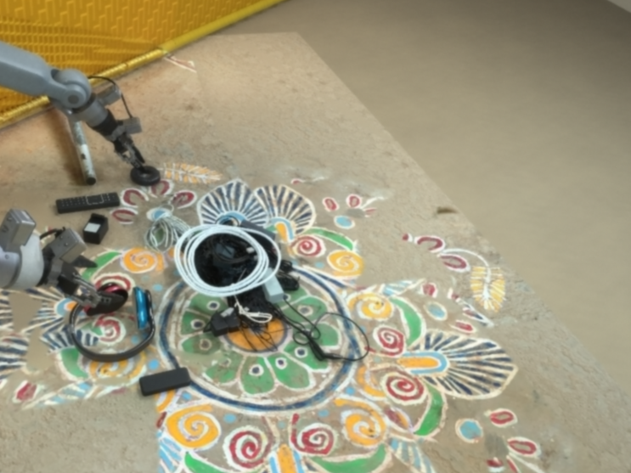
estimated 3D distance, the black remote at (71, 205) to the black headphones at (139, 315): 47 cm
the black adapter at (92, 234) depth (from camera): 162 cm
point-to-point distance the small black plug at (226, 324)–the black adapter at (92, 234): 43 cm
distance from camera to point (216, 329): 144 cm
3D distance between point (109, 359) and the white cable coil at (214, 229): 42 cm
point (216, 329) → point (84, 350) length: 28 cm
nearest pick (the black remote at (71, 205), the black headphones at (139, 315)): the black headphones
